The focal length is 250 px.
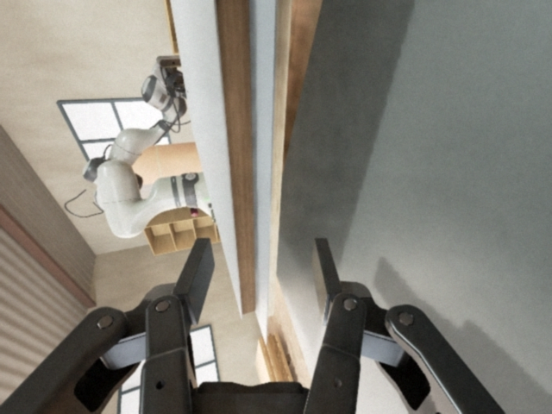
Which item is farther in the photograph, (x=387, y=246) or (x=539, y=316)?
(x=387, y=246)

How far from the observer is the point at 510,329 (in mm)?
87

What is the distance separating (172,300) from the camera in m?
0.093

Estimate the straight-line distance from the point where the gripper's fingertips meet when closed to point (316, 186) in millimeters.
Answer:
86

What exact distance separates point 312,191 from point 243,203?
0.203ft

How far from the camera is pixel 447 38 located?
0.292ft

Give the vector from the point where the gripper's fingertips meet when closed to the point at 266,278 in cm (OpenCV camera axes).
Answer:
(0.0, 3.4, 5.8)

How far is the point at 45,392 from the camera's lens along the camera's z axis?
0.221ft

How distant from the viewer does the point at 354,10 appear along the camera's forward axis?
129 millimetres

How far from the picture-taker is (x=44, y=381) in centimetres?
7.0

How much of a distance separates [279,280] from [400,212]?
0.908 feet

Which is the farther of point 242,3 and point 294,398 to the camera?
point 242,3

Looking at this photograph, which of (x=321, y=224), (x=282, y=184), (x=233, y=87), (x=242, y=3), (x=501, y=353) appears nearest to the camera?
(x=501, y=353)

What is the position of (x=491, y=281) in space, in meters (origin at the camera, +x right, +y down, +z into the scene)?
(0.078, 0.027, 0.090)

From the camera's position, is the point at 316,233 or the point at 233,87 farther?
the point at 316,233

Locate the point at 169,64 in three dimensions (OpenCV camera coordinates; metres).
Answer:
(-0.380, -0.509, 0.887)

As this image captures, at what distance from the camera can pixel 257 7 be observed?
0.112 metres

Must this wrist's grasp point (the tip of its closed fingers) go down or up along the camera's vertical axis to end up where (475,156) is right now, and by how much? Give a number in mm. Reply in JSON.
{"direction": "up", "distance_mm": 40}

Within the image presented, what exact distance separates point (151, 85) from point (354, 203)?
1.093 metres

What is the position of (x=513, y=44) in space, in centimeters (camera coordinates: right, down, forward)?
(6.9, -4.7, 7.2)

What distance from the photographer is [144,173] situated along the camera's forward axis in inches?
64.18

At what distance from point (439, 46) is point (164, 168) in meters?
1.779

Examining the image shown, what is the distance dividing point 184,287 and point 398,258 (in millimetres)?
107

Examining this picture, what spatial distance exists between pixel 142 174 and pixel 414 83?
179.2cm

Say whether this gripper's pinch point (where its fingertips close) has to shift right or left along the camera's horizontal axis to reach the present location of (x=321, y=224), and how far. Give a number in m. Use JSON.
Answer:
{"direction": "right", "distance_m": 0.046}

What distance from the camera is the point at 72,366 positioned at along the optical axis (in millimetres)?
73

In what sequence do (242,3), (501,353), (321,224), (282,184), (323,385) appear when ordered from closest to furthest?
1. (323,385)
2. (501,353)
3. (242,3)
4. (321,224)
5. (282,184)
